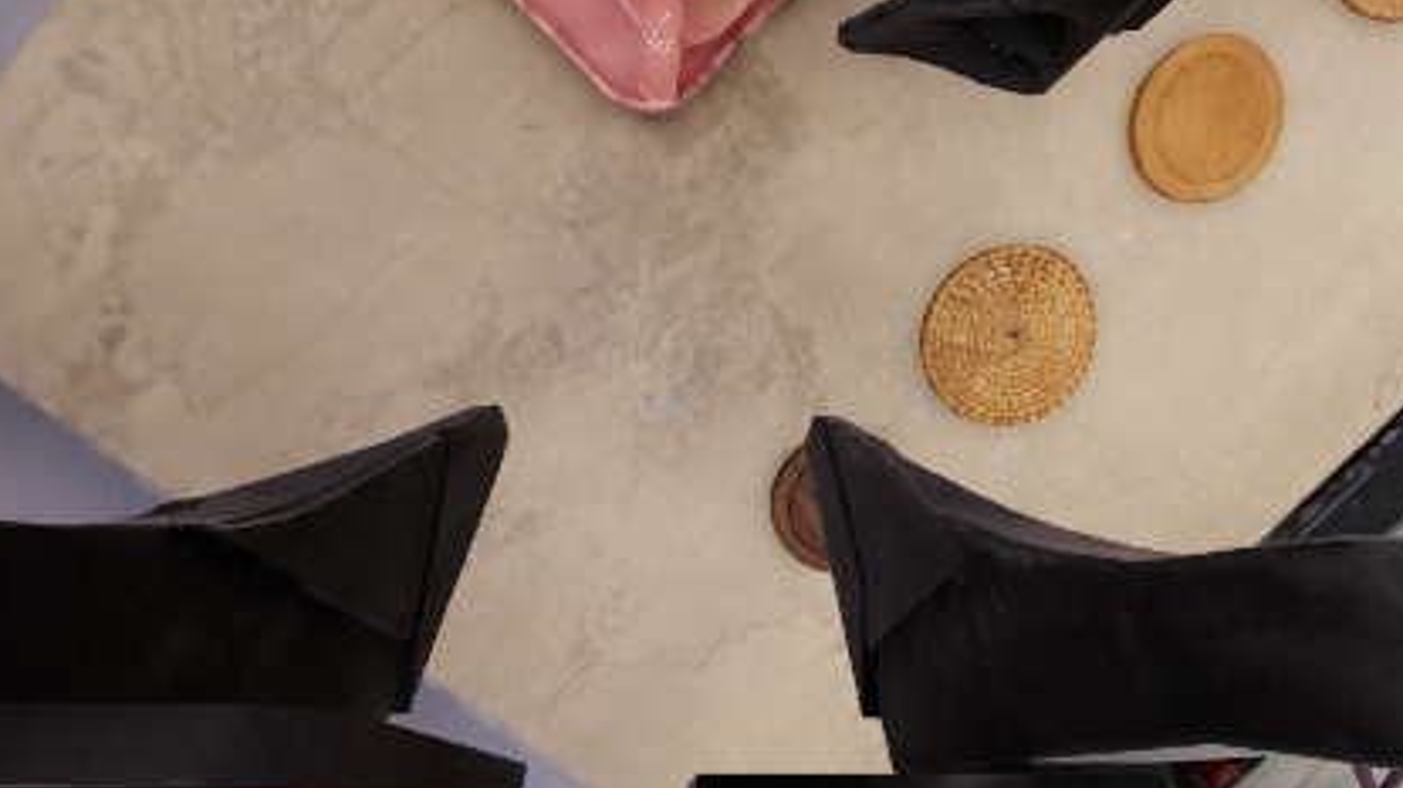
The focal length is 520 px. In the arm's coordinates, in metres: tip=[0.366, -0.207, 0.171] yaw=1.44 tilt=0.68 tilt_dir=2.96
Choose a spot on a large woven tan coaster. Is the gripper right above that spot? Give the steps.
Large woven tan coaster: pixel (992, 326)
Going straight down, the gripper lands at: (666, 326)
Error right in the image ≈ 0.189 m
Error up in the image ≈ 0.011 m
Image right, in the arm's axes = (cos(yaw), sin(yaw)) = (cos(1.44), sin(1.44)) = (0.130, 0.991)
Image up, in the arm's axes = (-sin(yaw), cos(yaw)) = (-0.991, 0.130)
Move = error right * image right + error up * image up = 0.189 * (0.130, 0.991) + 0.011 * (-0.991, 0.130) = (0.014, 0.189) m
New position = tip + move = (0.366, -0.207) + (0.014, 0.189) = (0.380, -0.018) m
Distance to move = sqrt(0.014^2 + 0.189^2) = 0.190 m
Lined up (within 0.02 m)? 0.190 >= 0.02, so no
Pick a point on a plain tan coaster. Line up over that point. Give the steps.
Plain tan coaster: pixel (1208, 153)
Going straight down, the gripper lands at: (666, 326)
Error right in the image ≈ 0.305 m
Error up in the image ≈ 0.117 m
Image right, in the arm's axes = (cos(yaw), sin(yaw)) = (cos(1.44), sin(1.44)) = (0.130, 0.991)
Image up, in the arm's axes = (-sin(yaw), cos(yaw)) = (-0.991, 0.130)
Move = error right * image right + error up * image up = 0.305 * (0.130, 0.991) + 0.117 * (-0.991, 0.130) = (-0.076, 0.317) m
New position = tip + move = (0.366, -0.207) + (-0.076, 0.317) = (0.290, 0.110) m
Distance to move = sqrt((-0.076)^2 + 0.317^2) = 0.326 m
Lined up already (within 0.02 m)? 0.326 >= 0.02, so no
